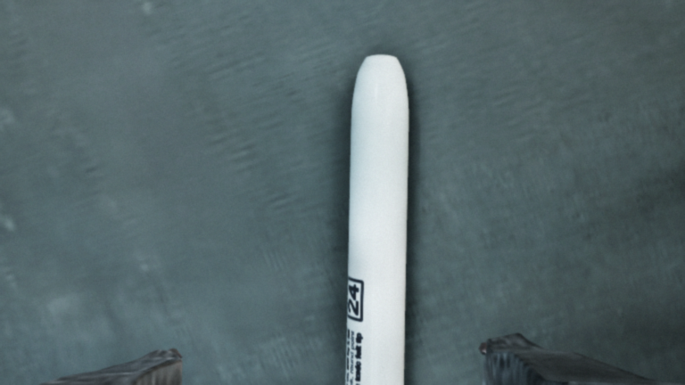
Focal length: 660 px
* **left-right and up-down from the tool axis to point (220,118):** left by 2.4 cm / up by 2.8 cm
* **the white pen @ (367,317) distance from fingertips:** 2.6 cm
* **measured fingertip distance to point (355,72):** 6.1 cm
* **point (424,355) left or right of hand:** right
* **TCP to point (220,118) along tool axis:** 4.6 cm
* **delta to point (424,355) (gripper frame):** right by 1.8 cm / down by 2.0 cm / forward by 3.3 cm
